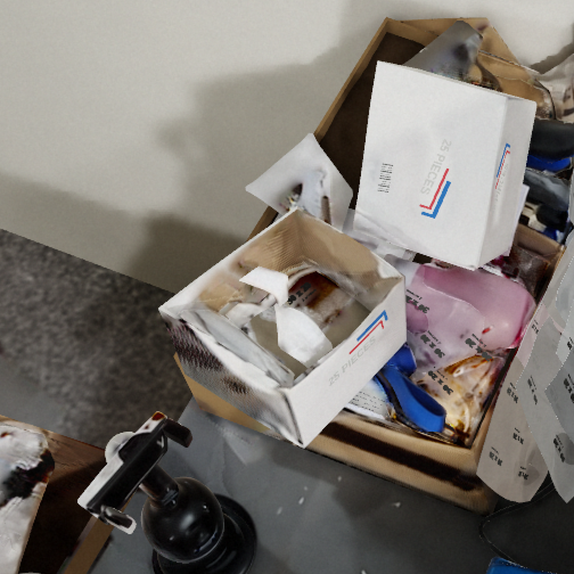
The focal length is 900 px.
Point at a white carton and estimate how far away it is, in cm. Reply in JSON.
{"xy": [304, 320], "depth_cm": 68.8}
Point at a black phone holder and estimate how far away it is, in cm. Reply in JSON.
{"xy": [218, 543], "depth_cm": 74.1}
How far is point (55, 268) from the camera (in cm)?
190.0
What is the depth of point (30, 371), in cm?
177.3
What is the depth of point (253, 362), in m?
0.665
